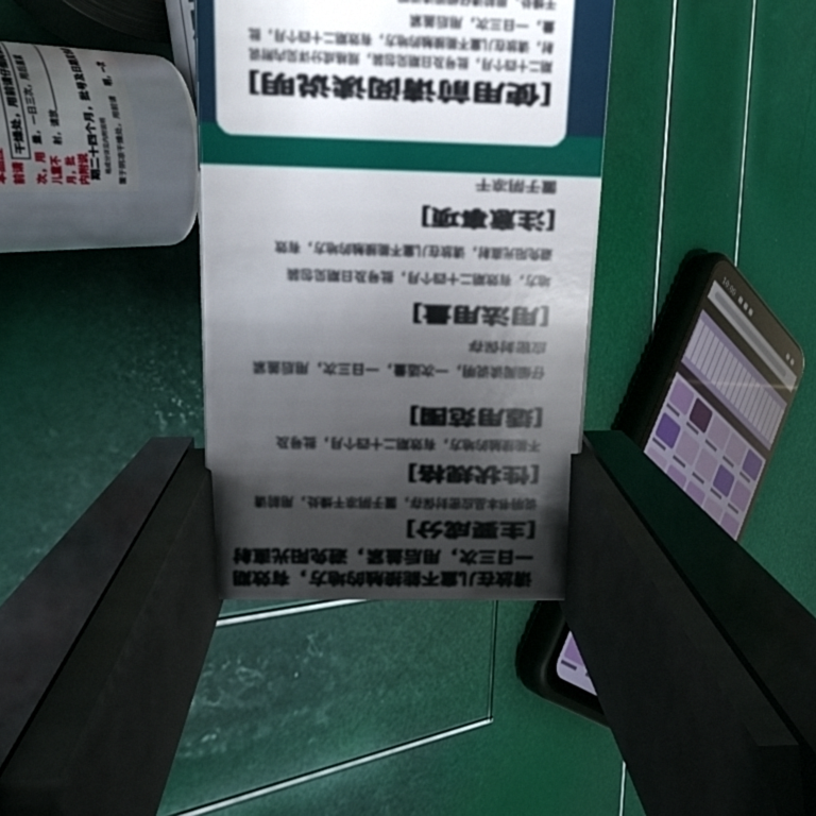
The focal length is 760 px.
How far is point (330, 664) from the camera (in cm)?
20.2
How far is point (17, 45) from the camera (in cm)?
12.6
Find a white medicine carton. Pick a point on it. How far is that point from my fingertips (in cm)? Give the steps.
Where the fingertips would meet: at (390, 506), depth: about 7.8 cm
White medicine carton: at (327, 228), depth: about 6.5 cm
Ahead = object depth - fingertip depth = 6.5 - 7.8 = -1.3 cm
Right of the fingertips: about -0.5 cm
Down from the fingertips: about -2.5 cm
Straight-line distance = sqrt(ahead^2 + right^2 + down^2) = sqrt((-1.3)^2 + (-0.5)^2 + (-2.5)^2) = 2.9 cm
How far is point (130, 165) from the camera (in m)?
0.13
